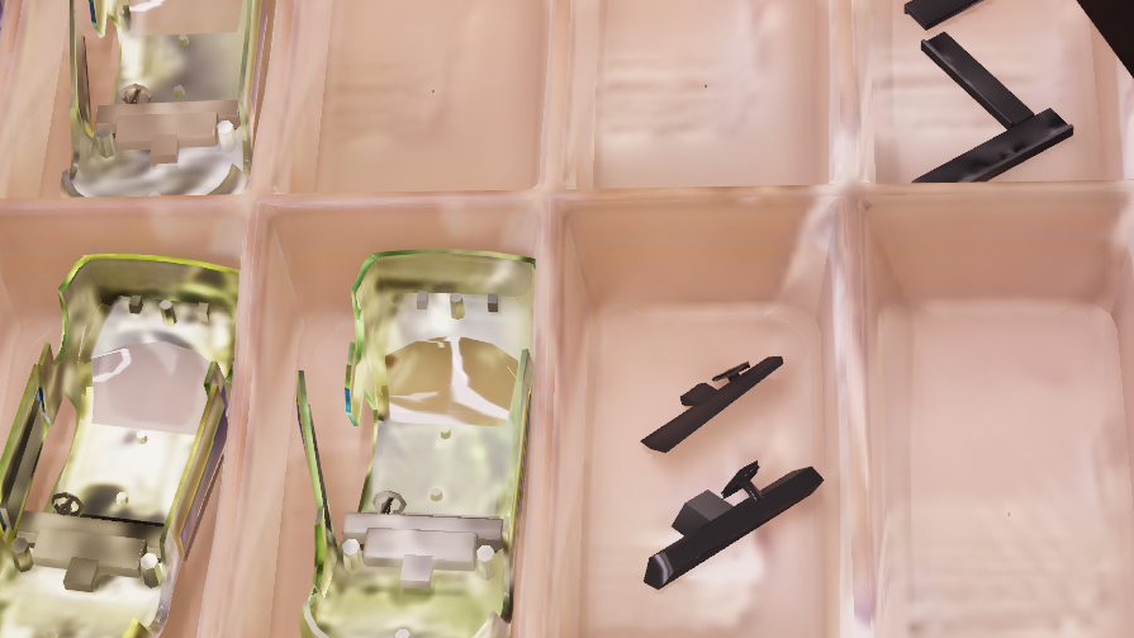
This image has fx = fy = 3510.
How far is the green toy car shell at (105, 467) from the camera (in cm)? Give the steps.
True size ≈ 5.4 cm
Opposite edges: (9, 434), (207, 502)
Size in pixels = √((207 - 9)² + (502 - 434)²) = 209 px
Distance = focal length · true size / size in pixels = 3510 · 5.4 / 209 = 90.7 cm
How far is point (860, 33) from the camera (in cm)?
98.7
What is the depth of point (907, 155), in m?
0.99
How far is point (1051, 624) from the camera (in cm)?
88.3
